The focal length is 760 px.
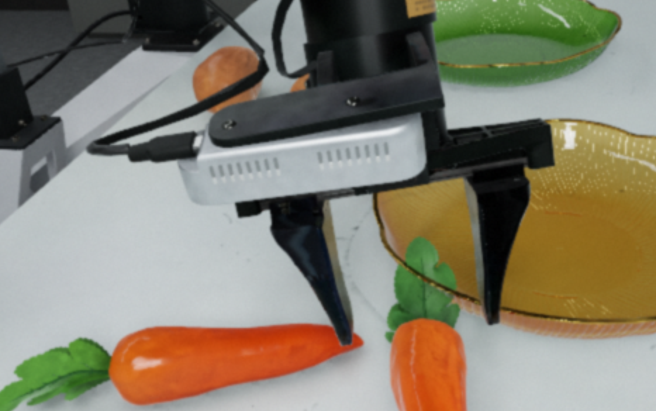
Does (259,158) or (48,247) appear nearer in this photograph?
(259,158)

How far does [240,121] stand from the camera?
0.892 ft

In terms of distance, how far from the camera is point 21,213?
2.020 ft

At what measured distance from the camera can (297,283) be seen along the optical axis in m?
0.505

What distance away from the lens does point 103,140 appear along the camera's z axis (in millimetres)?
302

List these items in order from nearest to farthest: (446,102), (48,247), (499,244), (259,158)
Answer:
(259,158) < (499,244) < (48,247) < (446,102)

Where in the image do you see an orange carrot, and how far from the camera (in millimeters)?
(430, 376), 375 millimeters

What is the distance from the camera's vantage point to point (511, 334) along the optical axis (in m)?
0.446

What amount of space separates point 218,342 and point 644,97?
0.501 m

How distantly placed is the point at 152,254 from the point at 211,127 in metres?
0.296

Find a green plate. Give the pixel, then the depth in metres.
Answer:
(463,27), 0.906 metres

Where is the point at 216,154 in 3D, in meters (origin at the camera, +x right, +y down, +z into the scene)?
(-0.039, -0.018, 0.266)

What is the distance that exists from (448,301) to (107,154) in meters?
0.225

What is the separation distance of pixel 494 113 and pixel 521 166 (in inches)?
15.17

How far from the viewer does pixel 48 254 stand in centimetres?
55.9

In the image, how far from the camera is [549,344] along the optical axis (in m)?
0.437

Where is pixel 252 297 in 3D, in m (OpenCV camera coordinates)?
(-0.050, 0.061, 0.495)

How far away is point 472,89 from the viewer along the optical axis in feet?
2.518
